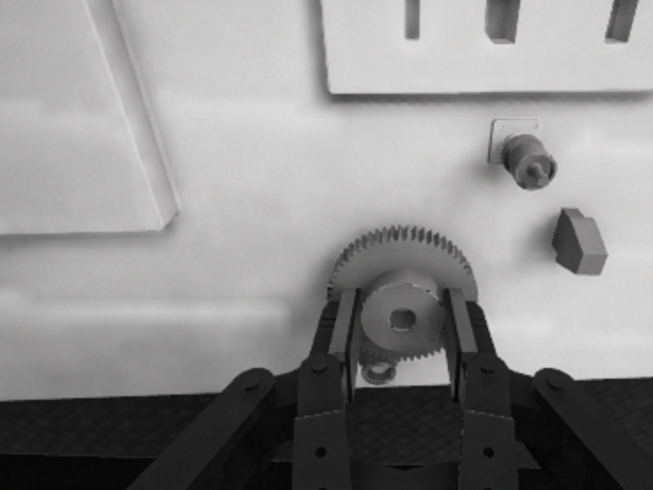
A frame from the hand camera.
[request] What is the depth value of the spot at pixel 499,36?
[reply] 119mm
[request] Are the camera and the gray stepped cylinder @ 528,165 separated by more than 50mm? Reply YES or NO.
[reply] YES
[request] From the camera, how far is the large gray gear @ 420,271?
[reply] 158mm
[request] The gray stepped cylinder @ 528,165 from the large gray gear @ 420,271, distance?
[reply] 60mm
[request] How far away from the viewer does the spot at pixel 531,446 sit?
[reply] 115mm
[request] Which of the two, the spot at pixel 469,344 or the spot at pixel 227,177, is further from the camera?
[reply] the spot at pixel 227,177
[request] How far away does the spot at pixel 303,46 sit from the point where this was shot?
[reply] 129mm
[request] How far from the camera would you say the spot at pixel 264,137 is?
[reply] 149mm
